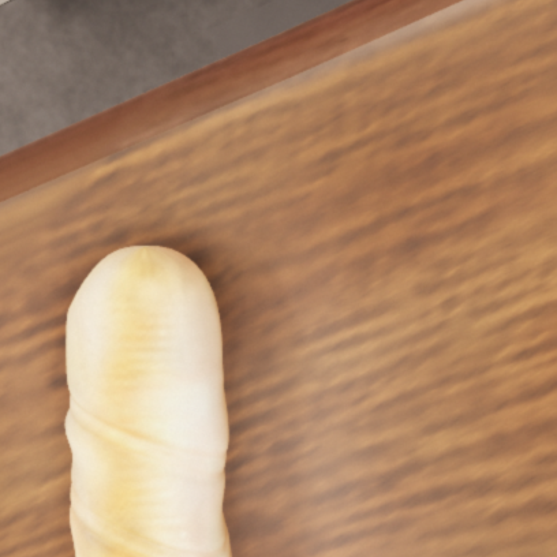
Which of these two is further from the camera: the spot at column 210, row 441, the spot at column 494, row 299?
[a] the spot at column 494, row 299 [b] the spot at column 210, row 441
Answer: [a]
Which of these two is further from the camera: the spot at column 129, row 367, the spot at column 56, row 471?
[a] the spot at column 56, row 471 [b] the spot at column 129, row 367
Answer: [a]
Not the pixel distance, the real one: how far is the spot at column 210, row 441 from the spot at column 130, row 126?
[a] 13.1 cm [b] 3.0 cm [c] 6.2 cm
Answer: [c]
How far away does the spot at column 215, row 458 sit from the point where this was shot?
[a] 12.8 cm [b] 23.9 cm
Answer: [a]
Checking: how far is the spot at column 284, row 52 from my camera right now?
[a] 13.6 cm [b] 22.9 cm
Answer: [a]
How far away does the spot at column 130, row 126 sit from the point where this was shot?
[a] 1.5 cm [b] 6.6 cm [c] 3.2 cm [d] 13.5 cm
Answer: [d]
